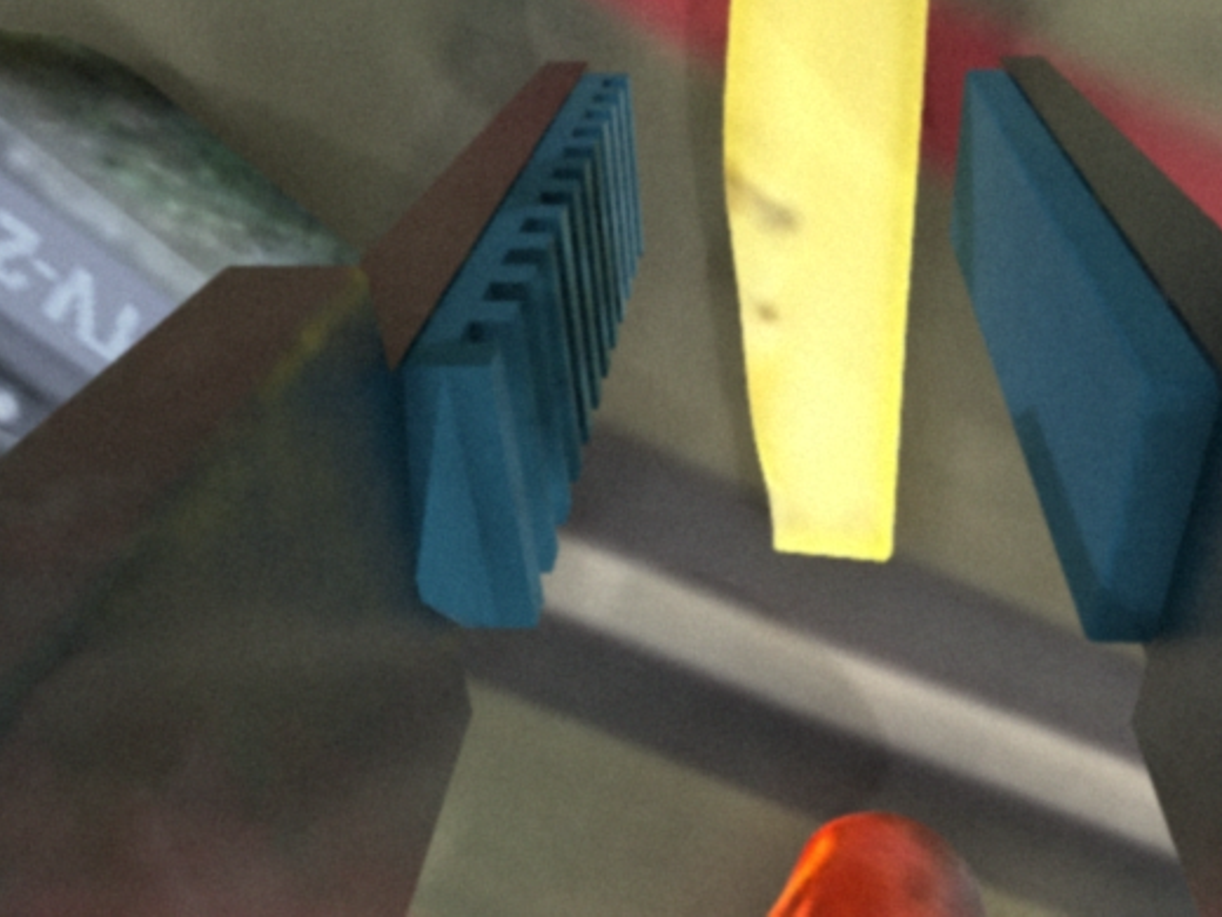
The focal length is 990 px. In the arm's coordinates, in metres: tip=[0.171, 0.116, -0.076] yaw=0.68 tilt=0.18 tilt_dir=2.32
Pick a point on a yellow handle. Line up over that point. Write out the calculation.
Yellow handle: pixel (849, 130)
Where the gripper would land: (792, 148)
Gap right in the image ~ 0.005 m
Gap up in the image ~ 0.002 m
Image right, in the arm's axes = (cos(yaw), sin(yaw)) = (cos(0.68), sin(0.68)) = (0.778, 0.629)
Image up, in the arm's axes = (-sin(yaw), cos(yaw)) = (-0.629, 0.778)
Move = gap right * image right + gap up * image up = 0.005 * (0.778, 0.629) + 0.002 * (-0.629, 0.778) = (0.003, 0.005) m
New position = tip + move = (0.171, 0.116) + (0.003, 0.005) = (0.174, 0.121) m
Length of the move = sqrt(0.003**2 + 0.005**2) = 0.006 m
Lined up to begin with (within 0.02 m)? 0.006 < 0.02, so yes
